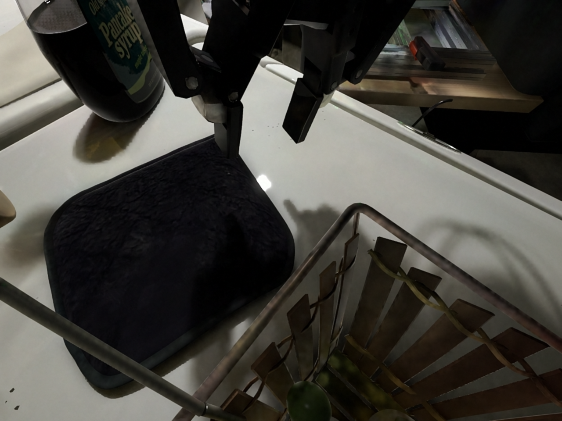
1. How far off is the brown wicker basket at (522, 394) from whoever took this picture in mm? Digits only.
84
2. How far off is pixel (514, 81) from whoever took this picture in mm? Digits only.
409
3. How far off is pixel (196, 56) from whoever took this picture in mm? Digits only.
85
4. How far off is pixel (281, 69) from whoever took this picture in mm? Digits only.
319
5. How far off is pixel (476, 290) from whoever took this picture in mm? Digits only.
73
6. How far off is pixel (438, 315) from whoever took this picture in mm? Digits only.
162
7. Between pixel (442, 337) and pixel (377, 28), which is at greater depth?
pixel (377, 28)
